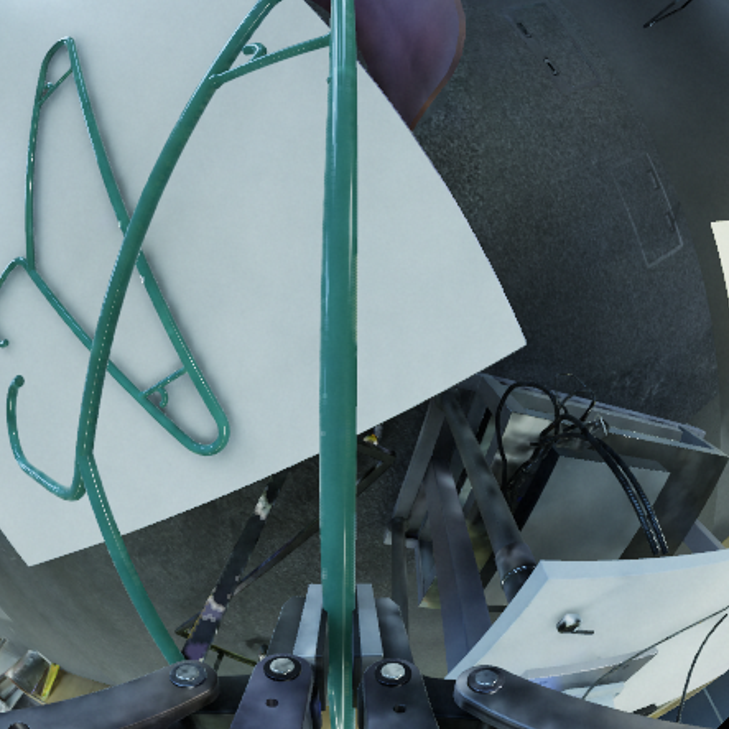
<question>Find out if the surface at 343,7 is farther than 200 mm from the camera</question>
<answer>No.</answer>
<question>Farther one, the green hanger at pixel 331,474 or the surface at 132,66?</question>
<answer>The surface at 132,66.</answer>
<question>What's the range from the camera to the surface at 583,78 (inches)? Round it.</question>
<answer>Around 28 in.</answer>
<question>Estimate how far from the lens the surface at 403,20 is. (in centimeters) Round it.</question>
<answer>Around 20 cm.</answer>
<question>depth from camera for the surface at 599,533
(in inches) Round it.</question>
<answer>Around 26 in.</answer>
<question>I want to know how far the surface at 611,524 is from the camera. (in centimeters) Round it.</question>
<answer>Around 65 cm.</answer>
